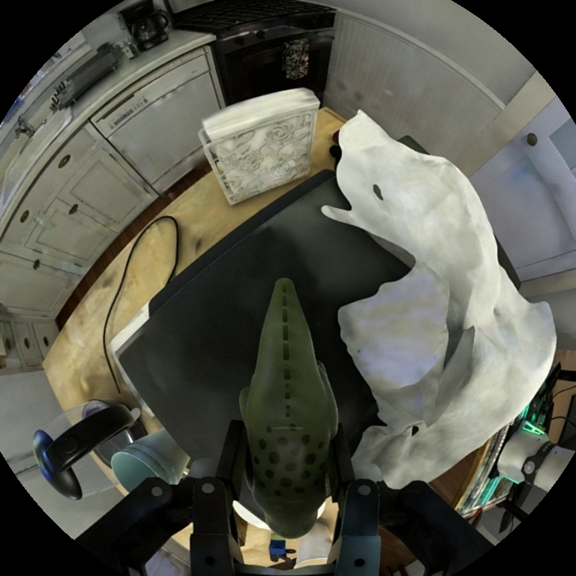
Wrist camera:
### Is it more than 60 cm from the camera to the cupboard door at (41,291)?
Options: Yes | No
Yes

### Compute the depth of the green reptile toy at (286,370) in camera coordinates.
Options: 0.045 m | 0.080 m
0.080 m

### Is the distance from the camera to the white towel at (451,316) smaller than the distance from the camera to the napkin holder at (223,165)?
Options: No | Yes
Yes

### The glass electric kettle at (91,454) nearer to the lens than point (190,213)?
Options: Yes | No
Yes

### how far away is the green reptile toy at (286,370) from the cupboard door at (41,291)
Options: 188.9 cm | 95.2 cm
188.9 cm

